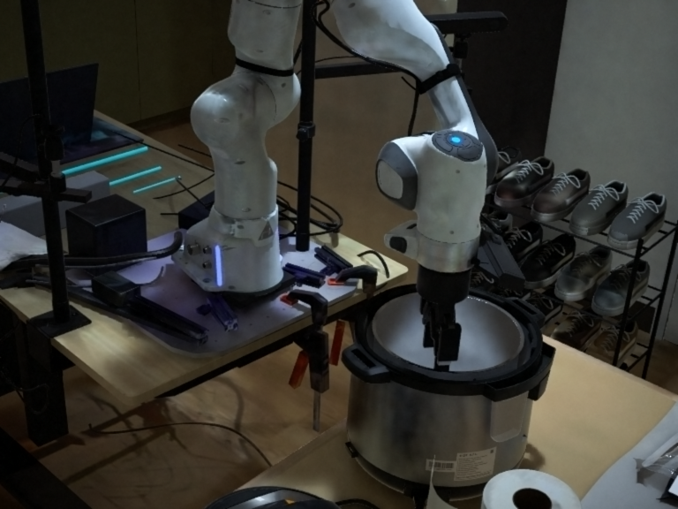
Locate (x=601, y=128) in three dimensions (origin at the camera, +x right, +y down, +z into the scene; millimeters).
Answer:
(869, -416, 3204)

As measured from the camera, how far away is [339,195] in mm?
3100

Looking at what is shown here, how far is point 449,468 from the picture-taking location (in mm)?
1356

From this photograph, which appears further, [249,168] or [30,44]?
[249,168]

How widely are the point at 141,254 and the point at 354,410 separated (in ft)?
1.88

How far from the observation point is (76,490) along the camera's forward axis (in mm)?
2513

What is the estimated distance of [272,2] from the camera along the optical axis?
4.968 feet

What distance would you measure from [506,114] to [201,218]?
1.38 meters

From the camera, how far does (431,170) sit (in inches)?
49.79

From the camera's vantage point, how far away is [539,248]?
2854 mm

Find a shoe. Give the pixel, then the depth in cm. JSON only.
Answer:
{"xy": [557, 196], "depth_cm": 270.6}

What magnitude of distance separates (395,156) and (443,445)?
40.3 cm

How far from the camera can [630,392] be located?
1.69 metres

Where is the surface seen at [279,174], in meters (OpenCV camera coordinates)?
(-0.200, -0.268, 3.250)

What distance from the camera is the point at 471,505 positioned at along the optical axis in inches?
55.78

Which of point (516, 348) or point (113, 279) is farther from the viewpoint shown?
point (113, 279)

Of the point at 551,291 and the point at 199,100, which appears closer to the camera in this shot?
the point at 199,100

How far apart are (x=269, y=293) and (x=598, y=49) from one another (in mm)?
1801
